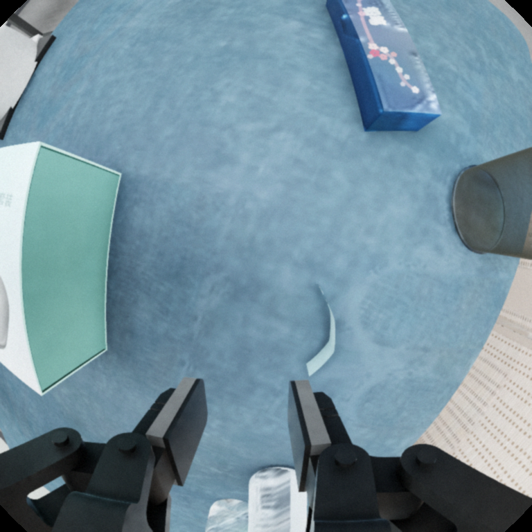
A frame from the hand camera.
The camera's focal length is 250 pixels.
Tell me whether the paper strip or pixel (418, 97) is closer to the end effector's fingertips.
the paper strip
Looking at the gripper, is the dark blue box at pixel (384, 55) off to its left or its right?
right
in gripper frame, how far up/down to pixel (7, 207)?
8.6 centimeters up
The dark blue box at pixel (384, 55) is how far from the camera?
approximately 11.8 centimeters
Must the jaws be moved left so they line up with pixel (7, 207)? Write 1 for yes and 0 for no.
1
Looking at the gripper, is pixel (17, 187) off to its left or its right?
left
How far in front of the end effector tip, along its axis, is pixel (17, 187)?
approximately 1.0 centimeters
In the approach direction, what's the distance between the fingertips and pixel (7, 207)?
approximately 1.1 centimeters
